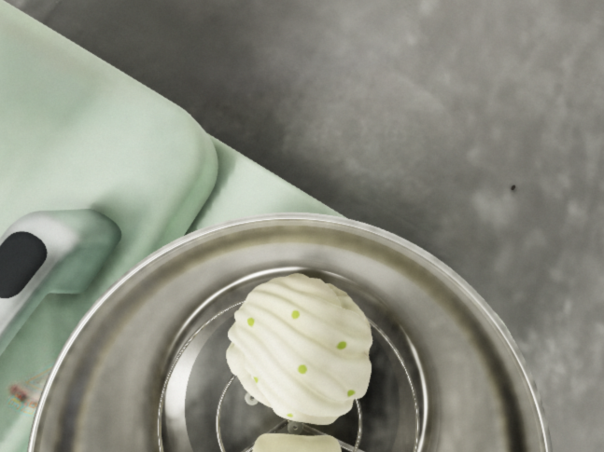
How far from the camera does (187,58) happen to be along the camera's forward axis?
0.302 metres

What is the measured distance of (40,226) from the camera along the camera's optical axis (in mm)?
158

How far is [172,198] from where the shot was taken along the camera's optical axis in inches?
7.81

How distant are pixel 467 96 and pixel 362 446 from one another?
8.81 inches

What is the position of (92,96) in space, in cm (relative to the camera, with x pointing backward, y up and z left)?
(-20.3, 5.7, 9.2)

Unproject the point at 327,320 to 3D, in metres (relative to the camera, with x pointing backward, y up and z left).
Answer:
(-0.158, -0.034, -0.009)

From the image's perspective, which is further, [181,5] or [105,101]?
[181,5]

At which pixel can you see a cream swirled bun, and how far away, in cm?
(324, 357), 15.5 cm

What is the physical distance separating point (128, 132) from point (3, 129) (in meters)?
0.054

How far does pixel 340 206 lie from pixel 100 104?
0.484 feet

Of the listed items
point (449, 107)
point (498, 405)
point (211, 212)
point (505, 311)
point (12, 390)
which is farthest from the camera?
point (449, 107)

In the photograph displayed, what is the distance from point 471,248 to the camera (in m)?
0.284

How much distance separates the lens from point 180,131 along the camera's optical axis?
0.201m

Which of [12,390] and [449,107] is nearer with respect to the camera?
[12,390]

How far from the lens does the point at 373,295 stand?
0.728ft

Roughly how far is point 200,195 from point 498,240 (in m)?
0.187

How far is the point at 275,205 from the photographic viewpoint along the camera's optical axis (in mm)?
229

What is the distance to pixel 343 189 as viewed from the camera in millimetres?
289
